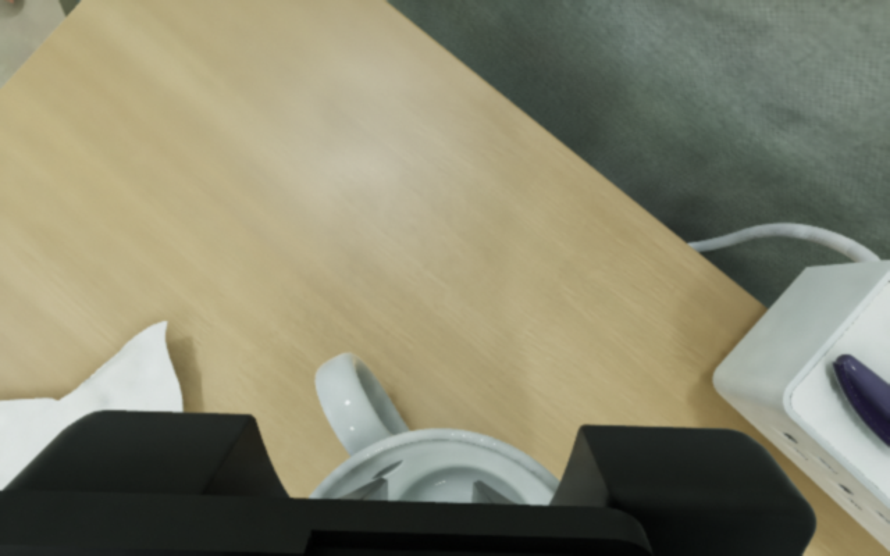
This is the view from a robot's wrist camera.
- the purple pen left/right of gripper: right
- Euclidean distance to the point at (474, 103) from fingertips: 19cm
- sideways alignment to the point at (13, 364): 21cm left
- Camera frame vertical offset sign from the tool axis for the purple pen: up
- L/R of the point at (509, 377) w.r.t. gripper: right
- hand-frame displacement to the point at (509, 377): 4cm right, 2cm down, 9cm forward
